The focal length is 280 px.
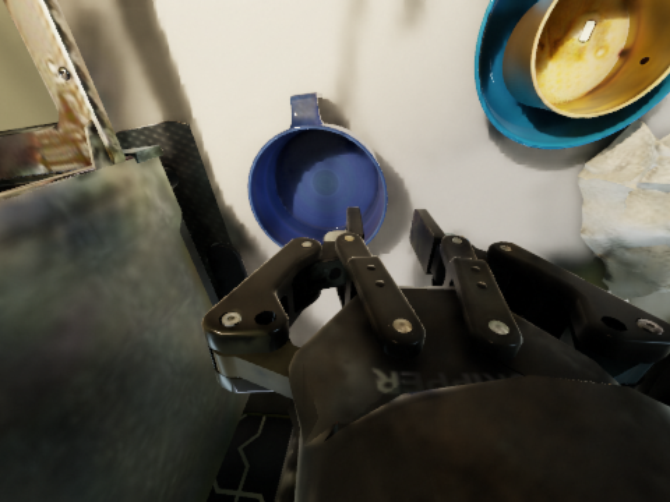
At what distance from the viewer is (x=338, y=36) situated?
0.671 feet

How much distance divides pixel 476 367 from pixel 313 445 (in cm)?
4.4

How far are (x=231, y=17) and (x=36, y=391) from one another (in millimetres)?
262

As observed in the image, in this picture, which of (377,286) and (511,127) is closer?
(377,286)

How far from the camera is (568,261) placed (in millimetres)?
268

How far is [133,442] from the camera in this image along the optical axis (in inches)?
7.86

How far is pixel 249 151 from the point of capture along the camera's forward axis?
25.6 centimetres

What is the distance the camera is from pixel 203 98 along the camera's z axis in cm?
23.8

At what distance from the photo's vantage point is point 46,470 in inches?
5.89

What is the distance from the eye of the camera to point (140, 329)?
210 mm

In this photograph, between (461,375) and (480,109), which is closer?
(461,375)

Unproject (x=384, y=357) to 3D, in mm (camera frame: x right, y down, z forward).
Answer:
(13, 27, 72)

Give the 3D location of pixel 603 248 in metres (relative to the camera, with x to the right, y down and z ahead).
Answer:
(0.232, -0.002, 0.243)

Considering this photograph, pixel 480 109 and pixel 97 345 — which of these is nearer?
pixel 97 345

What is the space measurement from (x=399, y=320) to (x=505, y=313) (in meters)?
0.031

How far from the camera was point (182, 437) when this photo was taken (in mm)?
245

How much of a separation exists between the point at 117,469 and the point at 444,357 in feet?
0.774
